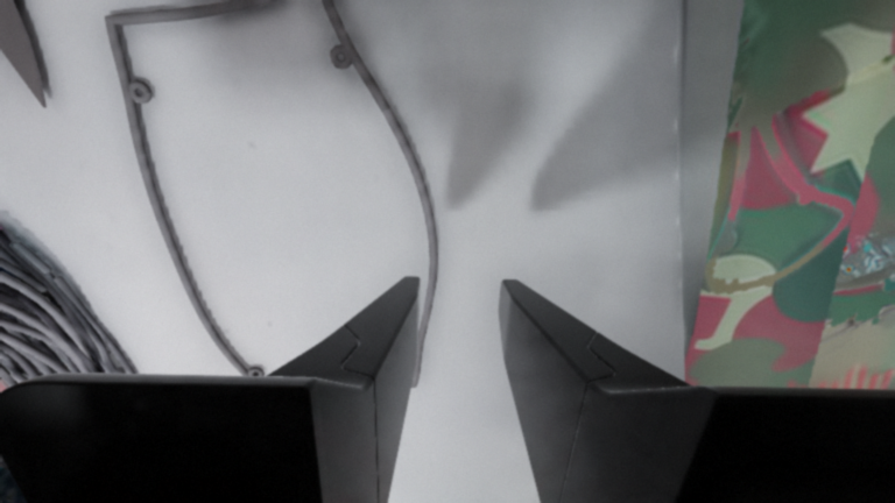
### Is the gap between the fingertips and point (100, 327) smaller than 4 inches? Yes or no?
No.

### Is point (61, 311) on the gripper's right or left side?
left

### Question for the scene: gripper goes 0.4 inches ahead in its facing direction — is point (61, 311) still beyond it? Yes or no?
Yes.

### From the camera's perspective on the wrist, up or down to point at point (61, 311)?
down

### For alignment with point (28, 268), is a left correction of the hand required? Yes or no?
Yes.

